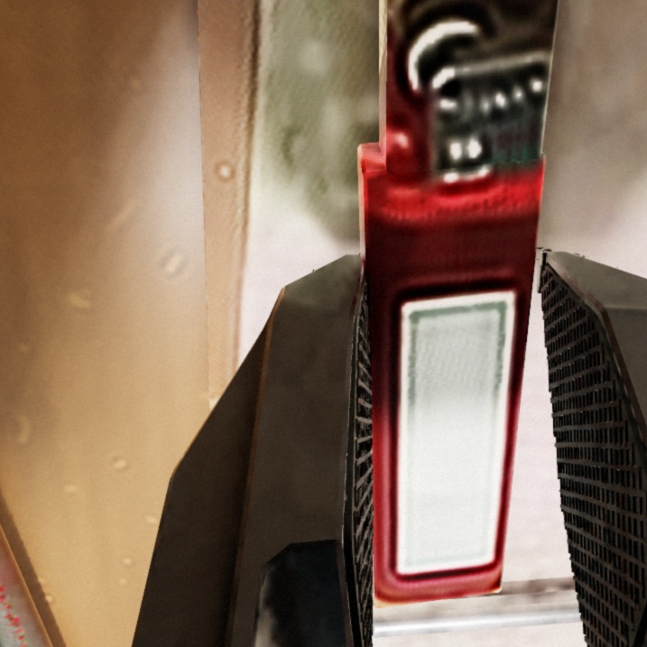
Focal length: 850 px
please estimate depth for the red rectangular block @ (431,207)
(Unit: meters)
0.089
What's the range from the camera to the spot at (578,87), in meters?
0.104
Tell me the distance from the viewpoint to the spot at (469,302). (Unit: meters)
0.095
Is it the spot at (614,633) or the spot at (531,174) that's closer to the camera?
spot at (614,633)
Check: the spot at (601,509) nearer than 0.2m to camera?
yes
Straight-line distance, the spot at (578,87) to the red rectangular block @ (431,207), in meters?
0.030
